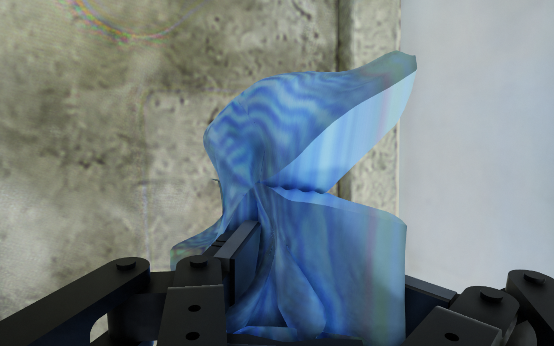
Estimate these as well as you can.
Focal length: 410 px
Prompt: What's the distance from my viewpoint to pixel (419, 194)? Answer in cm. Just the number.
Response: 27.7

Prompt: depth check: pixel (239, 72) beyond pixel (513, 34)? Return a boolean.
Response: True

Prompt: What distance separates pixel (337, 109) from pixel (89, 32)? Answer in cm. Just the number.
Response: 17.6

Prompt: Pixel (302, 286) closer than 21cm to the lens? Return a boolean.
Response: True

